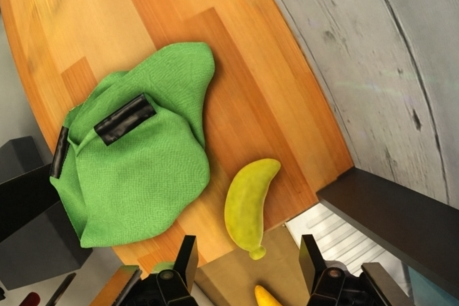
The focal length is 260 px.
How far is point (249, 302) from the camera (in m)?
0.331
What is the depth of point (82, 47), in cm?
19.3
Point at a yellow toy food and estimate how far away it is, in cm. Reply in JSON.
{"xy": [247, 227], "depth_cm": 19.5}
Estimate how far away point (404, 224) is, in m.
0.132
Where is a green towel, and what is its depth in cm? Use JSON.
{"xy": [120, 191], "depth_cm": 19.1}
